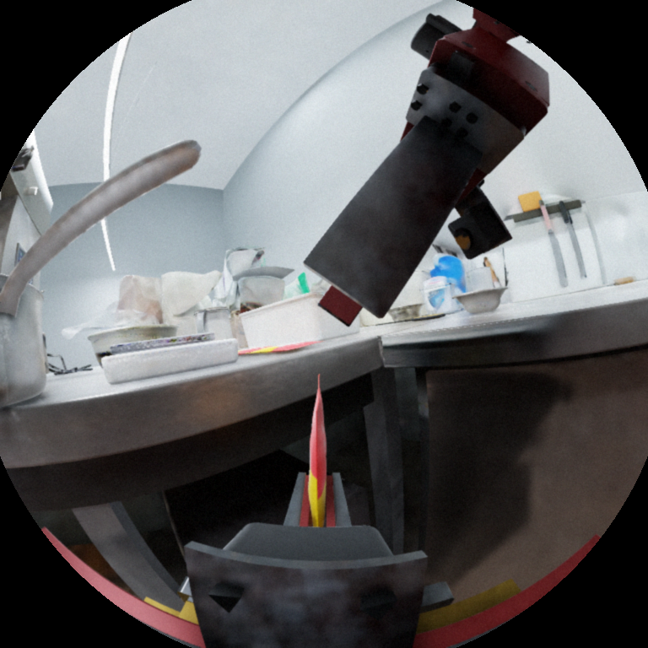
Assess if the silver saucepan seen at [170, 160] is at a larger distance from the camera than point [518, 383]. Nope.
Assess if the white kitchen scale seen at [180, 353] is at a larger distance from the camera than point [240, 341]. Nope.
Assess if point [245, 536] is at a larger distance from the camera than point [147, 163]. Nope.
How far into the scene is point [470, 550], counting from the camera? About 20.6 cm.
